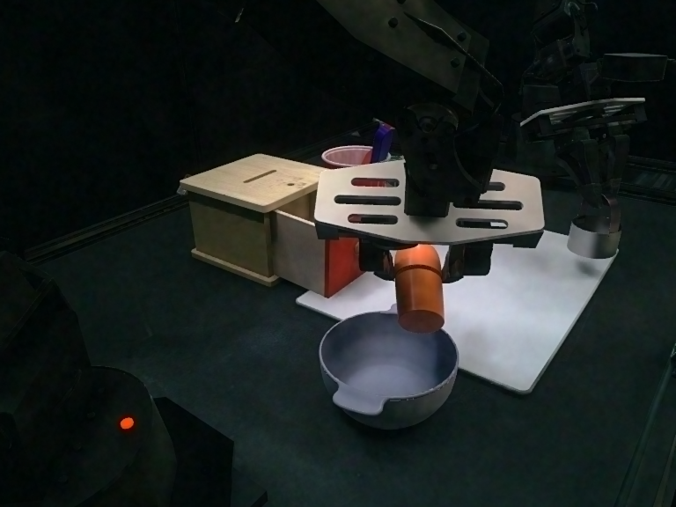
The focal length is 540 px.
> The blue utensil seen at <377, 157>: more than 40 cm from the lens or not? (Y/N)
Y.
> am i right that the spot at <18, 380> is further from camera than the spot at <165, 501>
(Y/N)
N.
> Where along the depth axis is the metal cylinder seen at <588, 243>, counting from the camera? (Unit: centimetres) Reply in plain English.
It's about 63.1 cm away.
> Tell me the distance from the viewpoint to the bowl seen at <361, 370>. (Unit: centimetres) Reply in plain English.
Looks like 51.0 cm.
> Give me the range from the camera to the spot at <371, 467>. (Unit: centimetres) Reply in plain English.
It's roughly 41.4 cm from the lens.
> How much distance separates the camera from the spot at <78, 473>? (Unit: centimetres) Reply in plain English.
I'd estimate 29.2 cm.
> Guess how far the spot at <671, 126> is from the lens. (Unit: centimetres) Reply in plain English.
102.6 cm or so.
